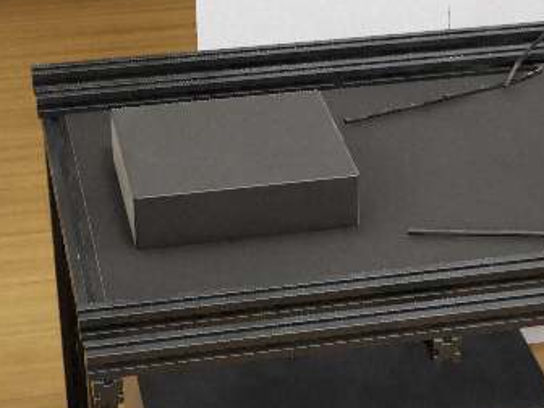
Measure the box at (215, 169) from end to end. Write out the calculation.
Actual span ≈ 27.1 cm
Endpoints: (118, 180), (350, 155)
Span in pixels = sqrt((350 - 118)^2 + (180 - 155)^2) = 233 px
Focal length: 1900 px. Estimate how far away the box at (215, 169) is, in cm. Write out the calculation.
Distance from the camera = focal length * actual span / span in pixels = 1900 * 27.1 / 233 = 221.0 cm
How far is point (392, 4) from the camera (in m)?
2.986
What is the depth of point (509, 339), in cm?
244.8
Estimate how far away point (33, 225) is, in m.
3.737
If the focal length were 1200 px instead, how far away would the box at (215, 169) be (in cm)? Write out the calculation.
Distance from the camera = focal length * actual span / span in pixels = 1200 * 27.1 / 233 = 139.6 cm
